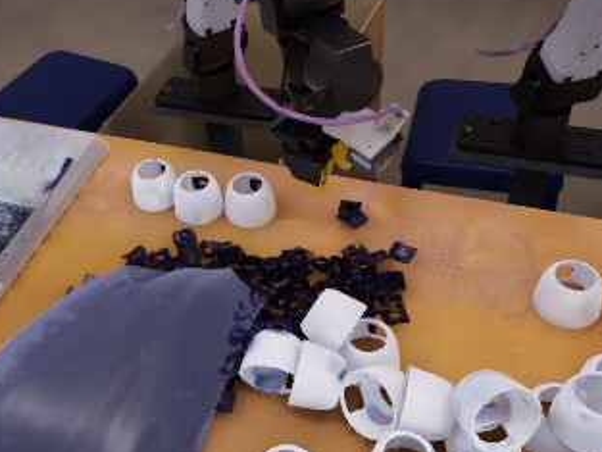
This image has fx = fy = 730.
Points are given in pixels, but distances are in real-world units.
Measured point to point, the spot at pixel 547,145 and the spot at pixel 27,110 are 3.9 ft apart.
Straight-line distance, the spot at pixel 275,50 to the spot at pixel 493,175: 1.9 ft.
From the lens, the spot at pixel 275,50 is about 5.4 ft away.
